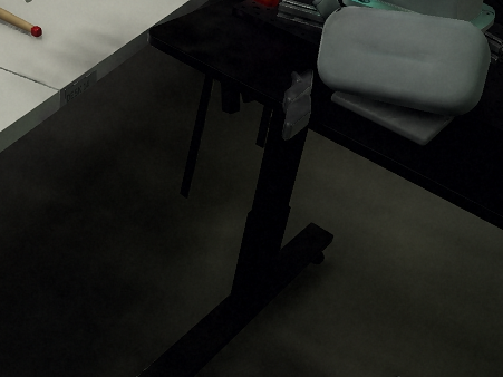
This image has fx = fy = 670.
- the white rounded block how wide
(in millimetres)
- 125 millimeters
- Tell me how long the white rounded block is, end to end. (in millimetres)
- 183 millimeters
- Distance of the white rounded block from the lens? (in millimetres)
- 727 millimeters
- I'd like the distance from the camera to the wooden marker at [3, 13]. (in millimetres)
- 911 millimeters
